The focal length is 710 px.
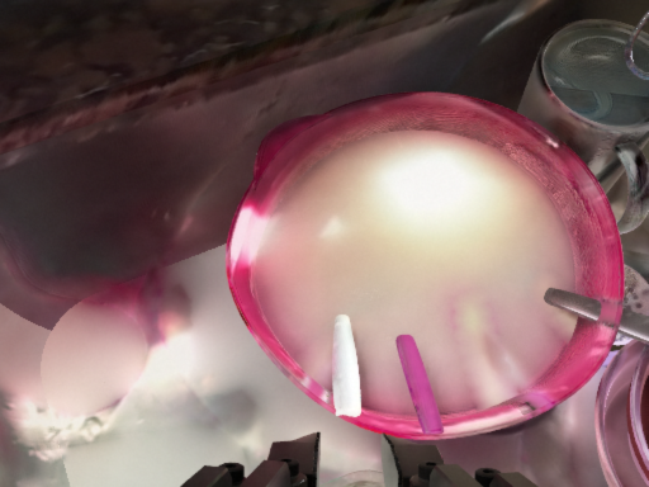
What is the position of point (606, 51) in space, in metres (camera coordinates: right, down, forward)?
(0.158, -0.108, 0.401)

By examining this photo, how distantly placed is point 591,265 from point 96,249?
27.8cm

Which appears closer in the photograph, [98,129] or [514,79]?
[98,129]

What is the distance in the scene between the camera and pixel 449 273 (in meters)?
0.37

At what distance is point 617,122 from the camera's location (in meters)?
0.38

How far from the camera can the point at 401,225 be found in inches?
15.16

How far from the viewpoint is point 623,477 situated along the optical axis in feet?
1.23

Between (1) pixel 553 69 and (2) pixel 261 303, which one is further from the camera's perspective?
(1) pixel 553 69

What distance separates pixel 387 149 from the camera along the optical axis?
16.09 inches

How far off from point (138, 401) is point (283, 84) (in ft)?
0.62

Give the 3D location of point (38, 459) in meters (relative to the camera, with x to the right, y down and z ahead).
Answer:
(-0.151, 0.114, 0.377)

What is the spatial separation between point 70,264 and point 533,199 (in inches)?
10.57

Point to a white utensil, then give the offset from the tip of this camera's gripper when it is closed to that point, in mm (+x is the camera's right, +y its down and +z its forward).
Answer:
(341,379), offset (-1, -2, 96)

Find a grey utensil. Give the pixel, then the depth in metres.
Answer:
(557,299), 0.361 metres

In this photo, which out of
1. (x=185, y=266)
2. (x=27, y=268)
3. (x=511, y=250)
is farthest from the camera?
(x=185, y=266)

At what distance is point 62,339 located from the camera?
41.1 centimetres

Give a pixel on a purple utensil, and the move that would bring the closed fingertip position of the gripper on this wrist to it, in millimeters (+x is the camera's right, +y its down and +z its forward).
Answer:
(421,402), offset (36, 7, 90)

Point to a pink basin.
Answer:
(432, 204)

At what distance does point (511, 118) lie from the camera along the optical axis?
39.6 cm

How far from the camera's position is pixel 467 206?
390mm

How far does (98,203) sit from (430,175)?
0.606 ft
